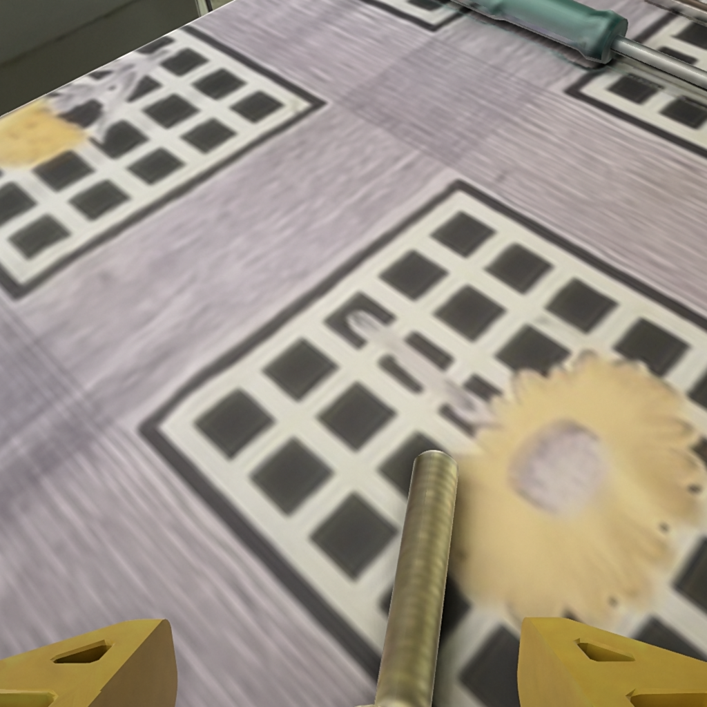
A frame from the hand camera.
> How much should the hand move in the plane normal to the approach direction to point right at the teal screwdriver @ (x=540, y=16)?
right 66 mm, up 98 mm
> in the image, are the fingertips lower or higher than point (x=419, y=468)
lower
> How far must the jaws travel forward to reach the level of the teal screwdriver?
~185 mm
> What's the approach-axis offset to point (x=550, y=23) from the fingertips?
~183 mm
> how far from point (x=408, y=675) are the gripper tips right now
~25 mm
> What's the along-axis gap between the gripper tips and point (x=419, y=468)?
~48 mm
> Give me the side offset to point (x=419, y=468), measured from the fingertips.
right 15 mm
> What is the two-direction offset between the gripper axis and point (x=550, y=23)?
right 69 mm, up 96 mm
